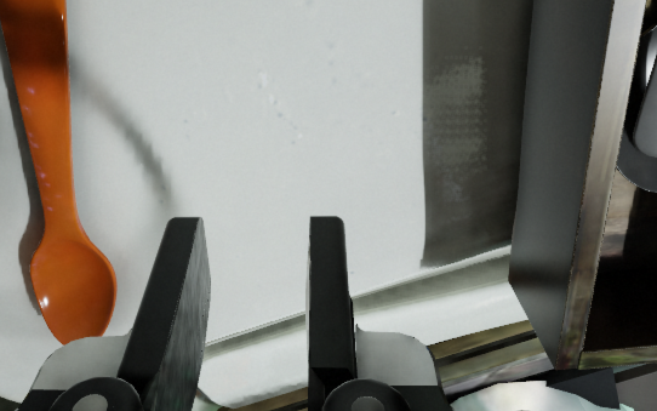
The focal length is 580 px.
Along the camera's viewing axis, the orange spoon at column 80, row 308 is 238 millimeters out.
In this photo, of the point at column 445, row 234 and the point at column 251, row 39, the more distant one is the point at column 445, row 234.
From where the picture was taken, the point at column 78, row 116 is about 202 millimeters away.
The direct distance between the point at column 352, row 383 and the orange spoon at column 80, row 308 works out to 194 millimeters.
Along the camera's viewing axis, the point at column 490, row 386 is 411 millimeters out.
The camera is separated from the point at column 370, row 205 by 227 millimeters.
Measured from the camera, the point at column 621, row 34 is 148 millimeters away.
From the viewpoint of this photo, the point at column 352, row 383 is 78 millimeters away.
